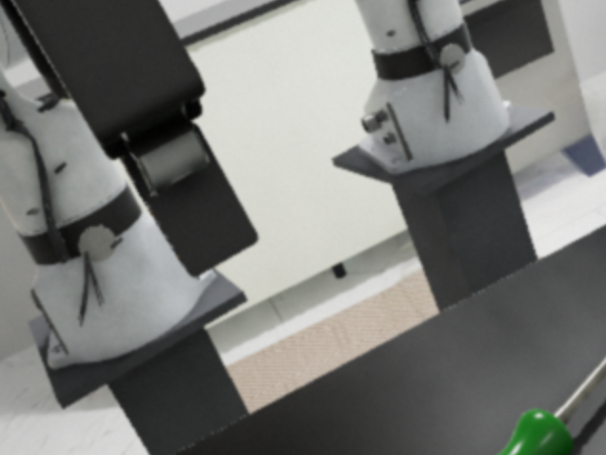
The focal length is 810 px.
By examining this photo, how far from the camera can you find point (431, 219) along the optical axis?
1.018 meters

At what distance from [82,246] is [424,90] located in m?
0.405

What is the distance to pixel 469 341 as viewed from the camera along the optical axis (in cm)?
42.1

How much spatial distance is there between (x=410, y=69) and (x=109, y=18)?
75.0 cm

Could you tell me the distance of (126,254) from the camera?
79.5 cm

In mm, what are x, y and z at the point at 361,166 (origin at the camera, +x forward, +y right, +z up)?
(1026, 75, 78)

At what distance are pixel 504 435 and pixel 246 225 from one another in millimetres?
187

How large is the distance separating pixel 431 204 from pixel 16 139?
49.0 centimetres

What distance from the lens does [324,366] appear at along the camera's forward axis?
2.227m

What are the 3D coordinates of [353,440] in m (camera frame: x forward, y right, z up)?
(0.388, 0.025, -0.102)

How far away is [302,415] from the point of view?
423 millimetres

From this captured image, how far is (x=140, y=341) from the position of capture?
802 millimetres

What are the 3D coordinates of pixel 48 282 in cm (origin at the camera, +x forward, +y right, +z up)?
(80.0, -24.2, -5.2)

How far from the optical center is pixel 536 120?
936 mm

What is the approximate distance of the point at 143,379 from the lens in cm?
87.0

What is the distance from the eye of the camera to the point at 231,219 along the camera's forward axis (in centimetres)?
22.1
